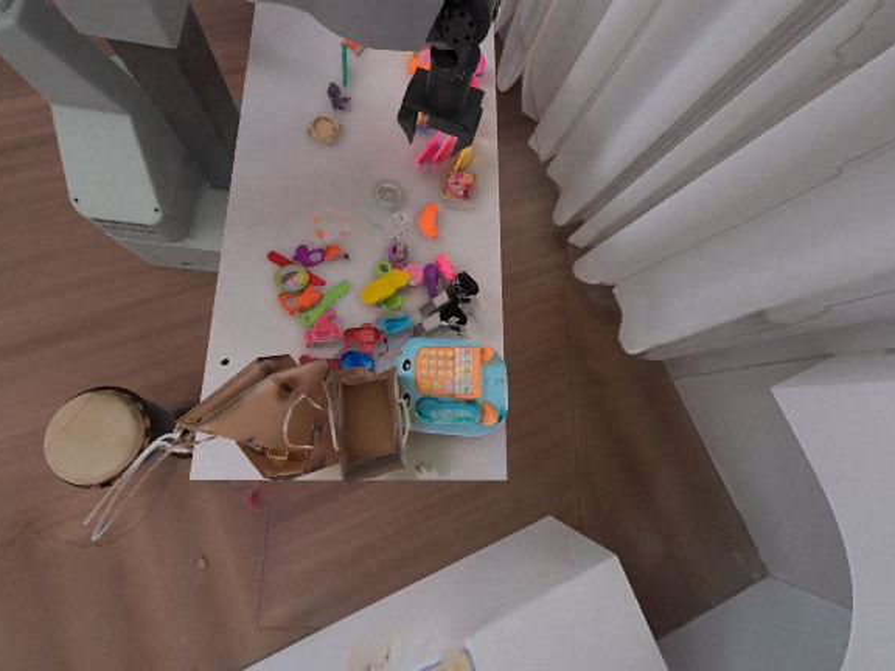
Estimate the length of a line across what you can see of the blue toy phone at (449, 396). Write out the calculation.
Actual span ≈ 14.1 cm
Edges: (447, 434), (454, 340)
Apparent span = √((454 − 447)² + (434 − 340)²) = 94 px
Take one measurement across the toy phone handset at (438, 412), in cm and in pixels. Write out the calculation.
Actual span ≈ 8.9 cm
Edges: (416, 411), (479, 414)
Apparent span = √((479 − 416)² + (414 − 411)²) = 63 px
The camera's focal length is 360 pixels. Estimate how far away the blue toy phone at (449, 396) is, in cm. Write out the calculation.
Depth = focal length × actual span / apparent span = 360 × 14.1 / 94 = 54.0 cm
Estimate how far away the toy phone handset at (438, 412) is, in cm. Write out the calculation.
Depth = focal length × actual span / apparent span = 360 × 8.9 / 63 = 50.9 cm
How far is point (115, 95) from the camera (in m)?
0.777
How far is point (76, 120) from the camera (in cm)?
80.4
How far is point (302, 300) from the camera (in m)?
0.593
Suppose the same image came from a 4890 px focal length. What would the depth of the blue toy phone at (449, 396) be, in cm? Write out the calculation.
Depth = focal length × actual span / apparent span = 4890 × 14.1 / 94 = 733.5 cm
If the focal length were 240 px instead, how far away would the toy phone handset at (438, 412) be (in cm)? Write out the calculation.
Depth = focal length × actual span / apparent span = 240 × 8.9 / 63 = 33.9 cm
